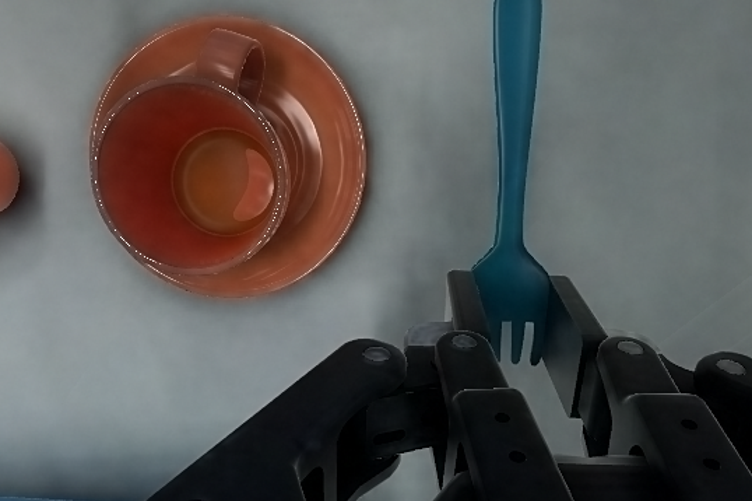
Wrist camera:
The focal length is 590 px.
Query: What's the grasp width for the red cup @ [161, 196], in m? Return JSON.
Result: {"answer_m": 0.057}
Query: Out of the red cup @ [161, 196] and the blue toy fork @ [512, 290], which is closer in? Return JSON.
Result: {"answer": "blue toy fork"}
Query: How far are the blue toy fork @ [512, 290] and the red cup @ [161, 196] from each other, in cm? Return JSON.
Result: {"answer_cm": 12.9}
